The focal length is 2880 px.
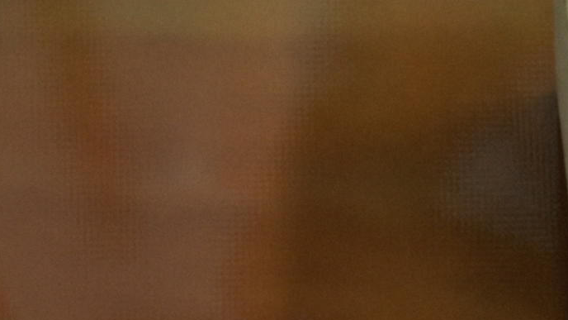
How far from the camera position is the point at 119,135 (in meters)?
0.56

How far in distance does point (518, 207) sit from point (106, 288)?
0.260ft

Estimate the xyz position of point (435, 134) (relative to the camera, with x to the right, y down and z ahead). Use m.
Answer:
(0.029, -0.005, 0.554)

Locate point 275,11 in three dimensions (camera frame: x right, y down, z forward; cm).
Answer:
(-0.2, -3.0, 57.4)

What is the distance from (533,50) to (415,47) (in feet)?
0.08

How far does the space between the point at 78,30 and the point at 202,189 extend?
0.05 metres

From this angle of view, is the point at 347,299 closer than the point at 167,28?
Yes

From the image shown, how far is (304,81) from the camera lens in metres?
0.56

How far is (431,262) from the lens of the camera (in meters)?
0.54

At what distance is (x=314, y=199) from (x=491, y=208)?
0.03m

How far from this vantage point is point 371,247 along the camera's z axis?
0.54m

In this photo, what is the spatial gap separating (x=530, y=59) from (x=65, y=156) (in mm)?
92

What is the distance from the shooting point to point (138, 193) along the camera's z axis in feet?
1.81

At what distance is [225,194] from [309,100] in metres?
0.03

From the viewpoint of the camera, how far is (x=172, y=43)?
572 mm

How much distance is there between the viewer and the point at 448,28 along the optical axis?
568 mm

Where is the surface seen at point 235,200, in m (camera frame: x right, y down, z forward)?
(-0.009, 0.008, 0.550)

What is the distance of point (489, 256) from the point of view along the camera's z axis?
53.7 cm

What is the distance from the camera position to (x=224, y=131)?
1.834 ft
